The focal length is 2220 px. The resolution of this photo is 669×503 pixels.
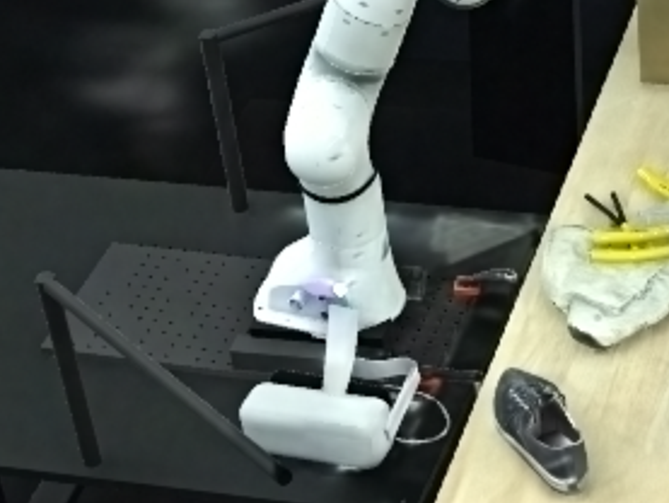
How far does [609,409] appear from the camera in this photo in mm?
2926

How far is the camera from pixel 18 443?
3.223 metres

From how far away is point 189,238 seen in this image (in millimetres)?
3582

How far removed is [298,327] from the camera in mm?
3244

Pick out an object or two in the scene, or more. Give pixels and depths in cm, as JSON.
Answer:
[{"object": "dark grey shoe", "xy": [520, 395], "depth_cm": 287.3}]

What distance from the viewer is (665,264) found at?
3.118m

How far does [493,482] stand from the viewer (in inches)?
111.90

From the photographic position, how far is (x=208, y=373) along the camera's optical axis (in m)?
3.290

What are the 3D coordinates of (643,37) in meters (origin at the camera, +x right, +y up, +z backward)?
(0.488, 0.338, -3.499)

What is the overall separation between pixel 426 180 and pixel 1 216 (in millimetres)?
1446

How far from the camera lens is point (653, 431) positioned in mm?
2880

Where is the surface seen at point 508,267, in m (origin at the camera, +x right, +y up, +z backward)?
(0.268, -0.024, -3.413)
